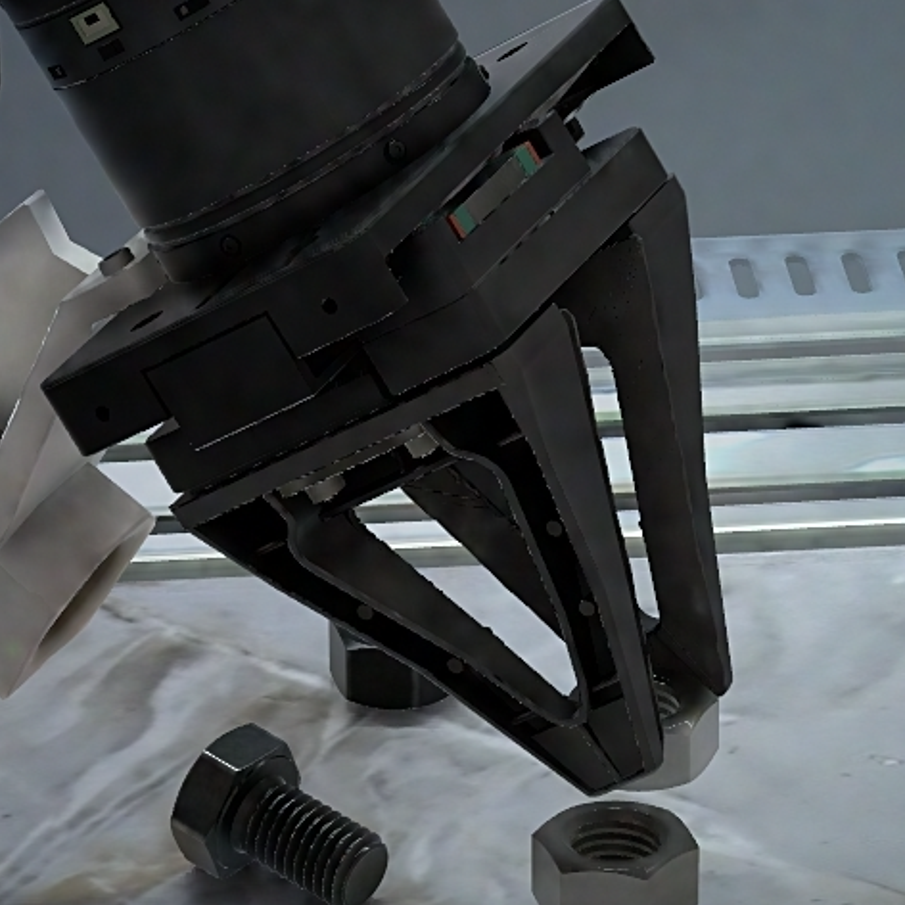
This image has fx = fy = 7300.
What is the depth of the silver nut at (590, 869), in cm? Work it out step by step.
Actual size ≈ 2.6 cm
Opposite edges: (531, 869), (699, 869)
Size in the image = 699 − 531 = 168 px
Depth = focal length × actual size / size in the image = 7300 × 2.6 / 168 = 113.0 cm
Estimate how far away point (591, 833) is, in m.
1.14
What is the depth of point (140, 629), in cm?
127.0
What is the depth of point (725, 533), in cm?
130.7
